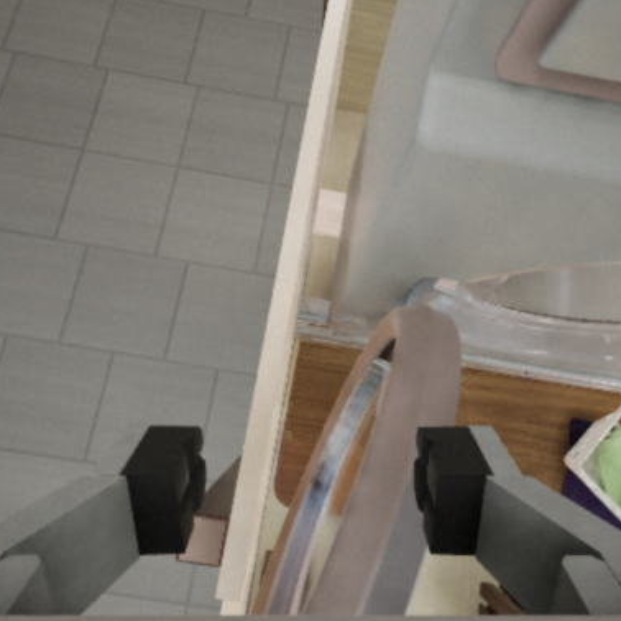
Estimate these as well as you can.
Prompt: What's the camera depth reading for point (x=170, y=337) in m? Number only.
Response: 1.35

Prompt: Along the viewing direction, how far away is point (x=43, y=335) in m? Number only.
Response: 1.34

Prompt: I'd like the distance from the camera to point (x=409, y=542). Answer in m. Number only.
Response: 0.14

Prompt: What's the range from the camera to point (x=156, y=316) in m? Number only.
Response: 1.37

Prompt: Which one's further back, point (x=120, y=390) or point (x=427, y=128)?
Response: point (x=120, y=390)

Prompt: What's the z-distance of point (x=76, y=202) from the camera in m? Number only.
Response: 1.42

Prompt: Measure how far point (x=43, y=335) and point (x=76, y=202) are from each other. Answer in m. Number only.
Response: 0.42

